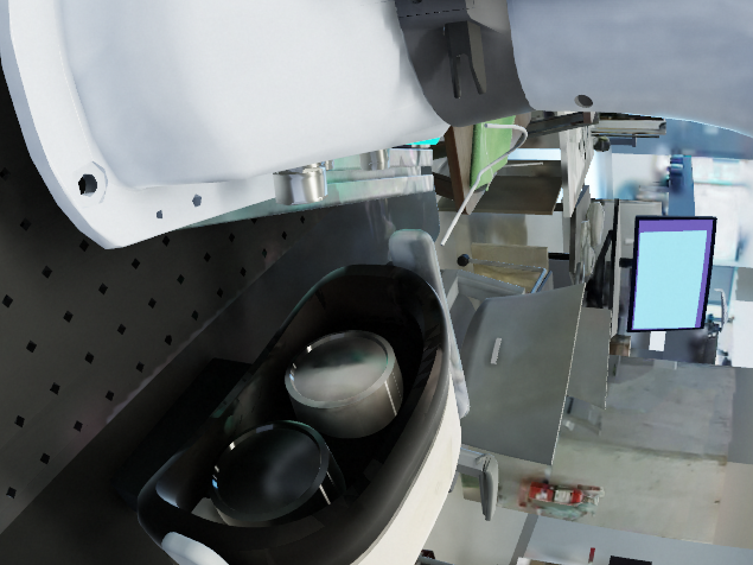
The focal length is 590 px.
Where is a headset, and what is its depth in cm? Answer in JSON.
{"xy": [257, 492], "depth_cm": 22.1}
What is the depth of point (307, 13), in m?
0.171
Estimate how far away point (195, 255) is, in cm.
33.4
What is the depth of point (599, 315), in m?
2.176
